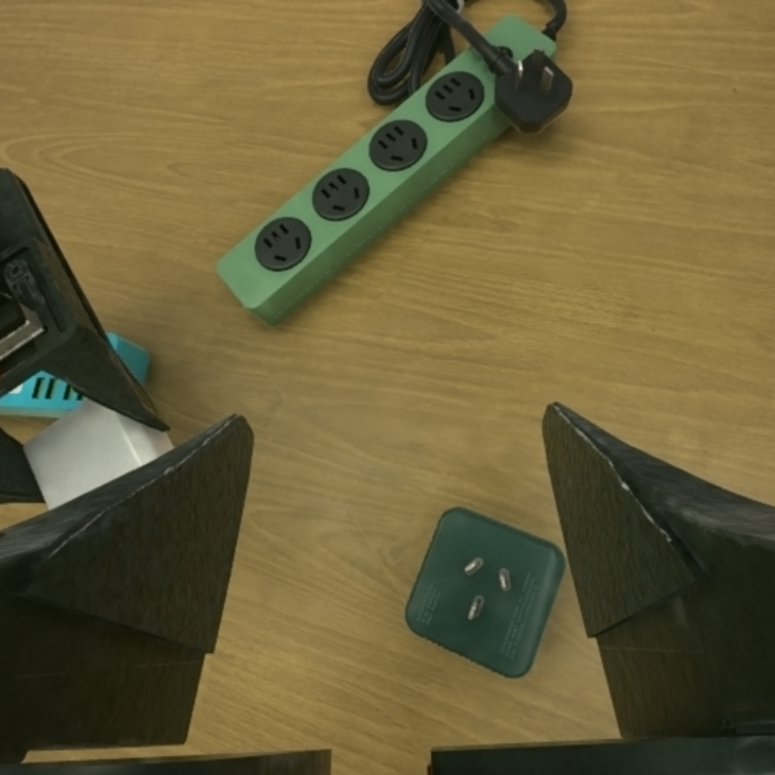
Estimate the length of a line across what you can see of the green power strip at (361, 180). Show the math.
True size ≈ 5.2 cm
Edges: (340, 156), (397, 222)
Size in pixels = sqrt((397 - 340)^2 + (222 - 156)^2) = 87 px
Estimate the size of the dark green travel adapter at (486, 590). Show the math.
True size ≈ 5.6 cm
Edges: (460, 656), (512, 526)
Size in pixels = sqrt((512 - 460)^2 + (656 - 526)^2) = 140 px
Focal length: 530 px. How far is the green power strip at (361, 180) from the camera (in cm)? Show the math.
Distance from the camera = focal length * true size / size in pixels = 530 * 5.2 / 87 = 31.7 cm
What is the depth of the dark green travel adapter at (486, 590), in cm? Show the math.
Distance from the camera = focal length * true size / size in pixels = 530 * 5.6 / 140 = 21.2 cm
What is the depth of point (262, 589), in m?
0.296
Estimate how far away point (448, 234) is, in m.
0.330
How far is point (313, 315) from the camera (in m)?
0.333
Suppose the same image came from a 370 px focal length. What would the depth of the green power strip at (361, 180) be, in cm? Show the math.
Distance from the camera = focal length * true size / size in pixels = 370 * 5.2 / 87 = 22.1 cm
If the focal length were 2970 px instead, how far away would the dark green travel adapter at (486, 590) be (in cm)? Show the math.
Distance from the camera = focal length * true size / size in pixels = 2970 * 5.6 / 140 = 118.8 cm
